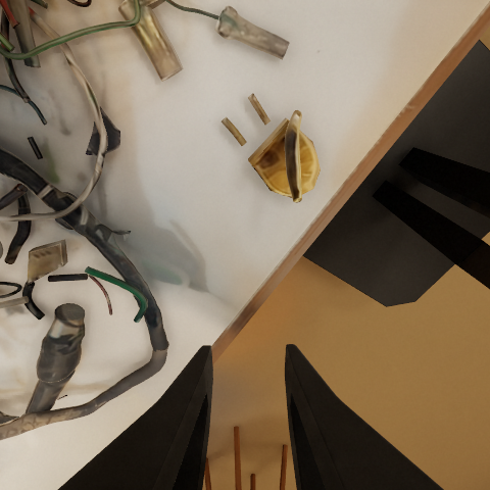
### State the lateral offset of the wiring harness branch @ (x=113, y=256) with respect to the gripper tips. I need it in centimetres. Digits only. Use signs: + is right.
-9

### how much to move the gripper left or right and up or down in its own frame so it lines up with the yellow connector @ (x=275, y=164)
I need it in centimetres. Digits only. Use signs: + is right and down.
[2, -4]

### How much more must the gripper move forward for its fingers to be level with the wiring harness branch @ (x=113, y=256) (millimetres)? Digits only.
101

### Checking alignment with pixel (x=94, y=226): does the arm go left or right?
left

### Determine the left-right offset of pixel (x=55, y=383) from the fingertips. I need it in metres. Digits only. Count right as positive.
-0.14

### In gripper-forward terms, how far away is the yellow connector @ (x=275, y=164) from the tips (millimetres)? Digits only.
105

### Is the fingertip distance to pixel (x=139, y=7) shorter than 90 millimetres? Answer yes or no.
no

